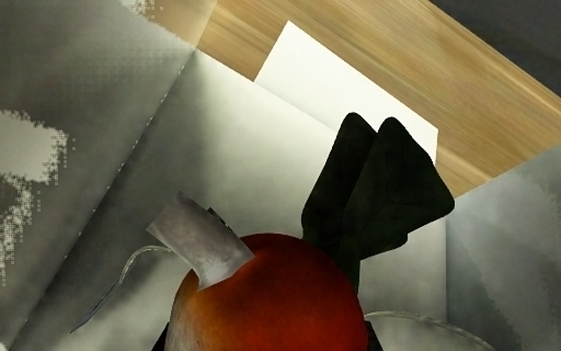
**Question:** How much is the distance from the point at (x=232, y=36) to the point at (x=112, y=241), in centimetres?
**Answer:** 24.6 centimetres

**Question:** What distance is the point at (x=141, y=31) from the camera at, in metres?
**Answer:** 0.116 metres

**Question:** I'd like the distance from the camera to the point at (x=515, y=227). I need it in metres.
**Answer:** 0.333 metres

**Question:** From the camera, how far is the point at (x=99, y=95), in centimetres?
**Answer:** 10.7 centimetres

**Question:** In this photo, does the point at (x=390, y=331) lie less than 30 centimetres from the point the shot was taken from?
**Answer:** yes

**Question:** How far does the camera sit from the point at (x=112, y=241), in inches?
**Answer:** 9.9 inches

